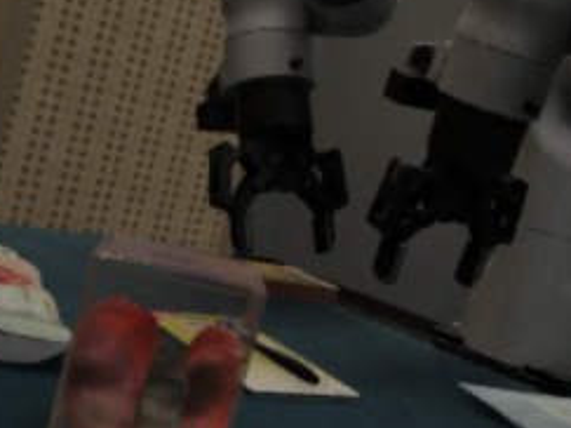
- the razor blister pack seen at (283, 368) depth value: 70 centimetres
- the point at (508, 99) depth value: 72 centimetres
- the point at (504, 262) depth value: 100 centimetres
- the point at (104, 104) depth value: 146 centimetres
